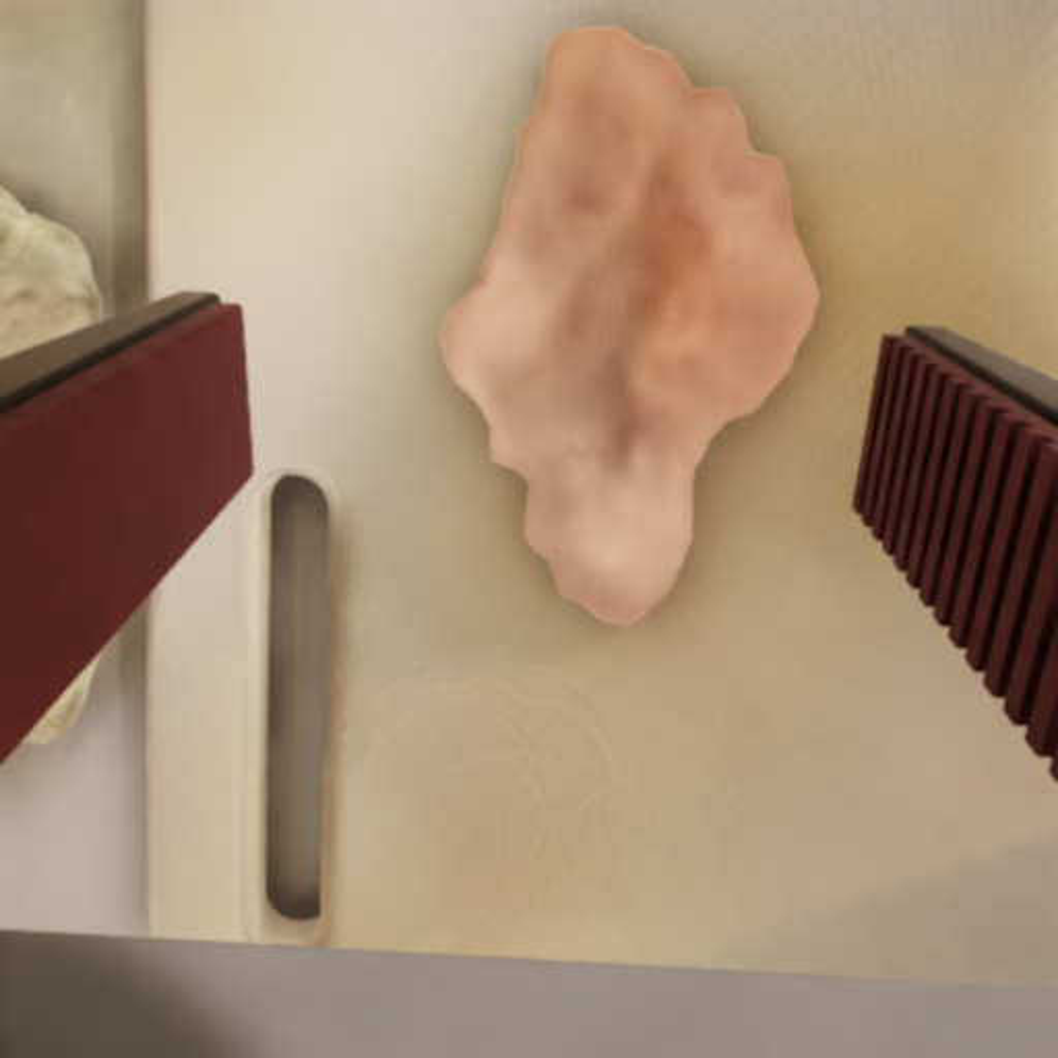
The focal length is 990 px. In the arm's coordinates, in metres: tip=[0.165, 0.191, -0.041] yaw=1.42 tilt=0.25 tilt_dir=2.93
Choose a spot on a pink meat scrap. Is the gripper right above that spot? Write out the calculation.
Pink meat scrap: at (687, 321)
Going straight down, the gripper lands at: (550, 388)
Error right in the picture ≈ 0.022 m
Error up in the picture ≈ 0.013 m
Picture right, in the arm's axes = (cos(yaw), sin(yaw)) = (cos(1.42), sin(1.42)) = (0.150, 0.989)
Picture up, in the arm's axes = (-sin(yaw), cos(yaw)) = (-0.989, 0.150)
Move = error right * picture right + error up * picture up = 0.022 * (0.150, 0.989) + 0.013 * (-0.989, 0.150) = (-0.010, 0.024) m
Goal = tip + move = (0.165, 0.191) + (-0.010, 0.024) = (0.155, 0.215) m
Length of the move = sqrt((-0.010)^2 + 0.024^2) = 0.026 m
Lined up (within 0.02 m)? 0.026 >= 0.02, so no
